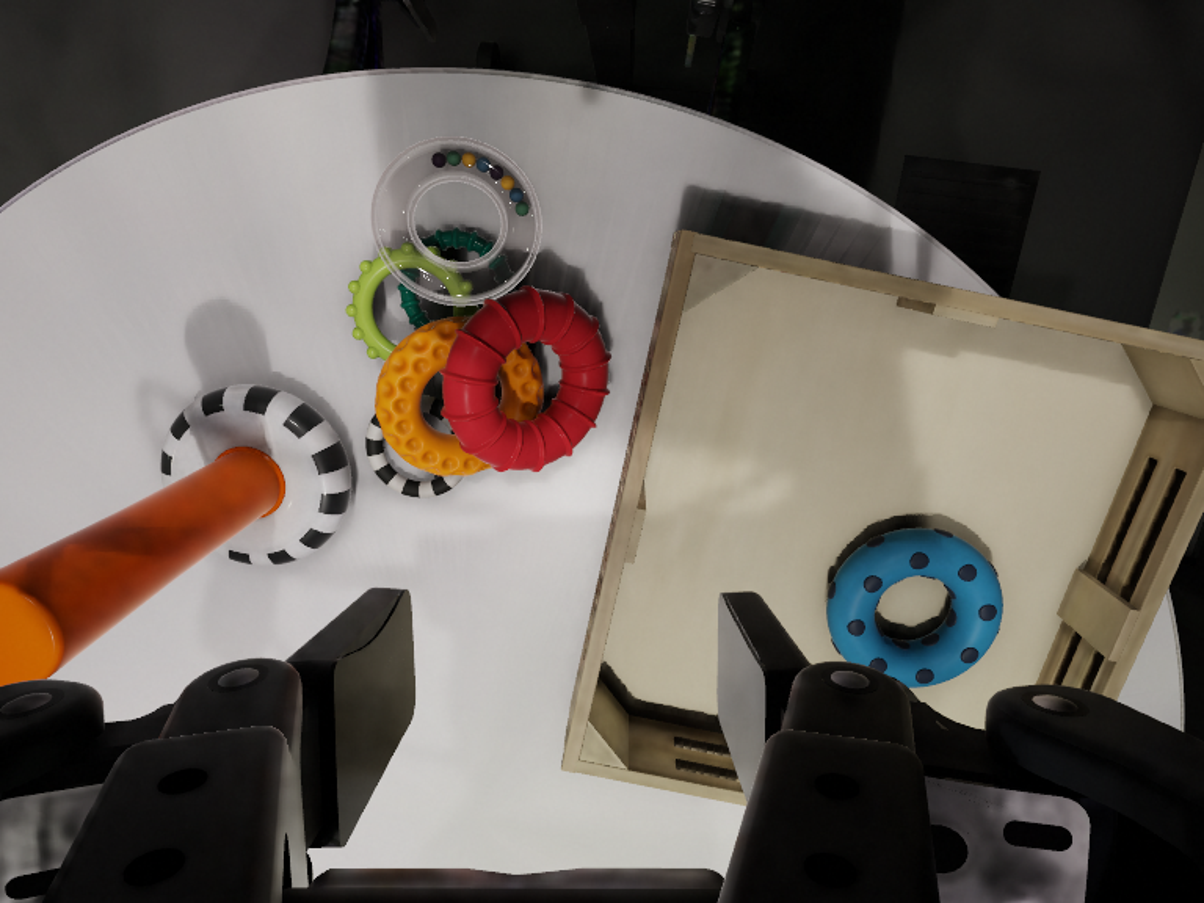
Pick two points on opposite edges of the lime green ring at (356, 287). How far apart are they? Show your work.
True span ≈ 5.0 cm
Endpoints: (366, 260), (372, 358)
Apparent span = √((372 - 366)² + (358 - 260)²) = 98 px
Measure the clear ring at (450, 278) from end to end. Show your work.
True span ≈ 8.2 cm
Endpoints: (369, 221), (542, 221)
Apparent span = 542 - 369 = 173 px
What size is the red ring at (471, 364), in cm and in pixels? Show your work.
True span ≈ 9.2 cm
Endpoints: (525, 285), (525, 469)
Apparent span = 469 - 285 = 184 px
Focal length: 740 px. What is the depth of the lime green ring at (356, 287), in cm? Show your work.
Depth = focal length × true span / apparent span = 740 × 5.0 / 98 = 37.8 cm
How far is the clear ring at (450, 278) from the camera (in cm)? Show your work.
Depth = focal length × true span / apparent span = 740 × 8.2 / 173 = 35.1 cm
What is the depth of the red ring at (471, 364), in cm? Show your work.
Depth = focal length × true span / apparent span = 740 × 9.2 / 184 = 37.0 cm
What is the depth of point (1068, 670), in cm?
42.4
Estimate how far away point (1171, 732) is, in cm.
6.8
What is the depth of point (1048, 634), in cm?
44.1
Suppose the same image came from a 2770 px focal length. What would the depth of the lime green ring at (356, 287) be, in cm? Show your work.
Depth = focal length × true span / apparent span = 2770 × 5.0 / 98 = 141.3 cm
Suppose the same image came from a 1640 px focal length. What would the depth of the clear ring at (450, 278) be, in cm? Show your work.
Depth = focal length × true span / apparent span = 1640 × 8.2 / 173 = 77.7 cm
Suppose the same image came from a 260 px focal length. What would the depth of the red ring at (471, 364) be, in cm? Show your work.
Depth = focal length × true span / apparent span = 260 × 9.2 / 184 = 13.0 cm
